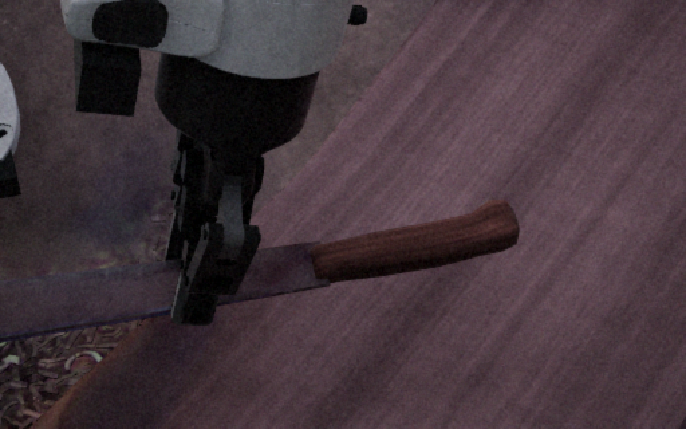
The distance from point (629,165) to the long machete at (306,260) is 23.4 cm.
The scene depth at the long machete at (306,260) is 73.2 cm.
The depth of point (629,165) is 84.1 cm.
The straight-line distance between point (74,327) and point (413,347) is 18.9 cm.
Of the two, point (334,398) and point (558,101), the one nearest the camera is point (334,398).
The real-world distance between point (558,101) and point (334,398) is approximately 27.3 cm.
